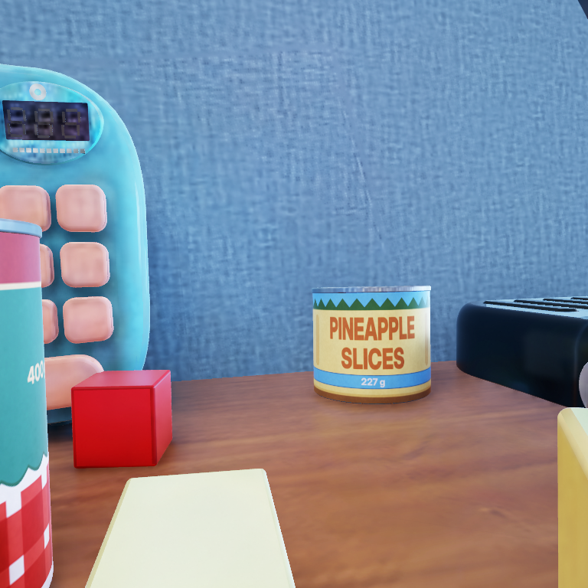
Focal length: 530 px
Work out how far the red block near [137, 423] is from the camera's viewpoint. 18.8 centimetres
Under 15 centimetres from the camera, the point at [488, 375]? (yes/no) no
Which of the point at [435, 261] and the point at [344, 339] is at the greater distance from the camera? the point at [435, 261]
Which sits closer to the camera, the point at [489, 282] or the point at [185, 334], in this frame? the point at [185, 334]
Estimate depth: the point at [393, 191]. 36.7 centimetres
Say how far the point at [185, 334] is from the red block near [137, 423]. 14.7 centimetres
